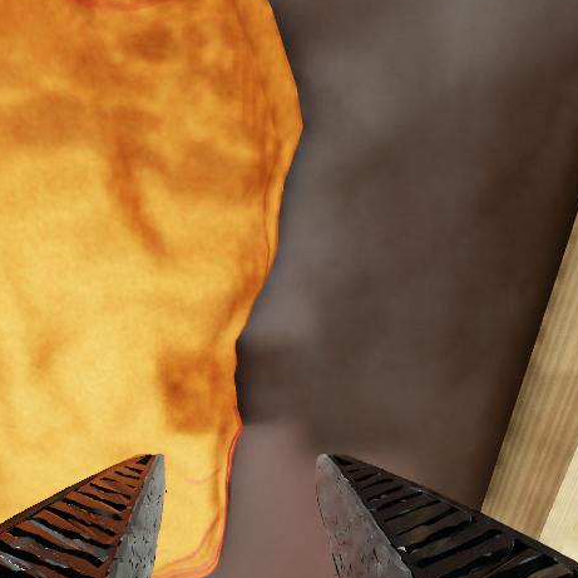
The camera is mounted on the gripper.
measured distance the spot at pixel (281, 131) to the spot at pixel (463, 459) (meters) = 0.119
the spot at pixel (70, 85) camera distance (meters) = 0.093
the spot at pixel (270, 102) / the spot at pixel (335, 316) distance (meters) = 0.058
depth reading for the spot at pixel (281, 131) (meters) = 0.108
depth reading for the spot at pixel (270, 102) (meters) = 0.105
